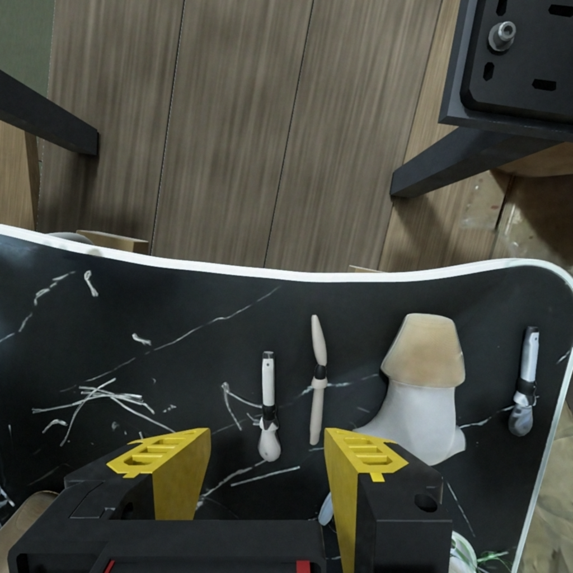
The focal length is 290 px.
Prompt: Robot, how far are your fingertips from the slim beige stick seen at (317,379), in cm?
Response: 6.8

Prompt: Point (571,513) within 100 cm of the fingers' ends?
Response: Yes

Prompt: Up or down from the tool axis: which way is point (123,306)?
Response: up

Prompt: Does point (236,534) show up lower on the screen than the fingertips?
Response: Yes

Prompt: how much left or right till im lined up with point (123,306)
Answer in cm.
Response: 10.8 to the left

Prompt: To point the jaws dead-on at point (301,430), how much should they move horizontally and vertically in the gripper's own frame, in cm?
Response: 2.2 to the right, 4.2 down

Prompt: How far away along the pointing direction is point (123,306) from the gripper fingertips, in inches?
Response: 2.7

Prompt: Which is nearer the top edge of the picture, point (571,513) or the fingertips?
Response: The fingertips

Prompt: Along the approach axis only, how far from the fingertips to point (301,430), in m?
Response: 0.070

